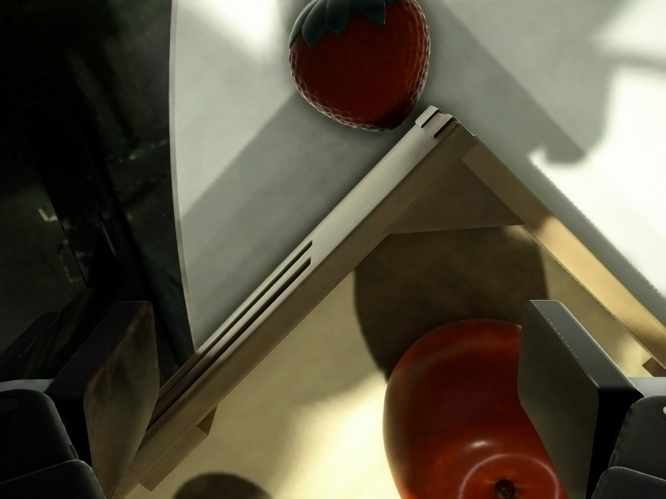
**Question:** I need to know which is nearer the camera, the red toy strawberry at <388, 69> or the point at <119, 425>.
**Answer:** the point at <119, 425>

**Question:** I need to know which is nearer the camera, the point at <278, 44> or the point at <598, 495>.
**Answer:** the point at <598, 495>

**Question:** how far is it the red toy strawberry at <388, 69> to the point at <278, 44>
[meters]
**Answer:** approximately 0.06 metres

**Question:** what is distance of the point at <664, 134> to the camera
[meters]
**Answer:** approximately 0.24 metres

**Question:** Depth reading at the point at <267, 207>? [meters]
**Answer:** approximately 0.25 metres

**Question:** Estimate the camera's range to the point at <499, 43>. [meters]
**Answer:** approximately 0.23 metres

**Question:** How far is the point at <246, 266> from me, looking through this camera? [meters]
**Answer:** approximately 0.25 metres

